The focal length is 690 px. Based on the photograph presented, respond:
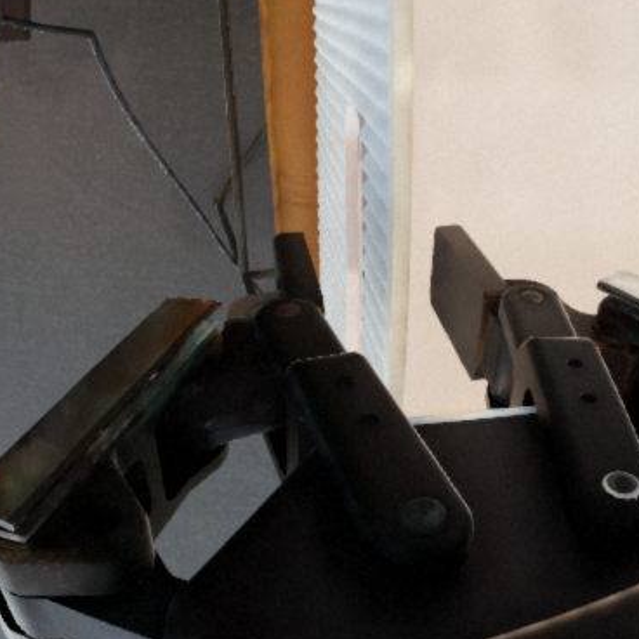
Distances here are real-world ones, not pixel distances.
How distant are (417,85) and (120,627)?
0.814 ft

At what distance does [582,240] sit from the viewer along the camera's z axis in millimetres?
323

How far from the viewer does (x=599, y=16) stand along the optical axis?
27.0 cm

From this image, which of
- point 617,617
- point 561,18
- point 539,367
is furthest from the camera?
point 561,18

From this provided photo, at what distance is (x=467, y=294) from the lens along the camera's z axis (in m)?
0.146

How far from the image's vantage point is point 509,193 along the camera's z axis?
30.4 cm

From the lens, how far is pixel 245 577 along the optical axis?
74 millimetres

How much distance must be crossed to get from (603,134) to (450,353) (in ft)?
0.424

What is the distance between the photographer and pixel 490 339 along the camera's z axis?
137 mm

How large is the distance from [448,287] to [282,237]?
4.0 cm

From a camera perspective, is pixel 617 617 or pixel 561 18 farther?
pixel 561 18

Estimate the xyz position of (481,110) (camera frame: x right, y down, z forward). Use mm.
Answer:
(71, -89, 283)

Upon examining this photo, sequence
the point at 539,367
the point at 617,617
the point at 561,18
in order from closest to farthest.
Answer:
the point at 617,617 → the point at 539,367 → the point at 561,18

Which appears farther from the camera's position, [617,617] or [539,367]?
[539,367]

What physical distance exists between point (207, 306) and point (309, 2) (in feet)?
0.659

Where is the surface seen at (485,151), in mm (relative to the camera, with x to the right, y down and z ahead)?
(73, -73, 293)

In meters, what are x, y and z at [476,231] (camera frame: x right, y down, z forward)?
(0.072, -0.040, 0.311)

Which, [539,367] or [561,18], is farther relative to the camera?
[561,18]

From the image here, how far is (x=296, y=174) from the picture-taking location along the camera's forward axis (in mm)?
314

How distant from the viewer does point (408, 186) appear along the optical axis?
0.129 meters

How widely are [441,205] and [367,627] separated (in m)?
0.252

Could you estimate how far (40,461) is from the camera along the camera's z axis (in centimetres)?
8.0
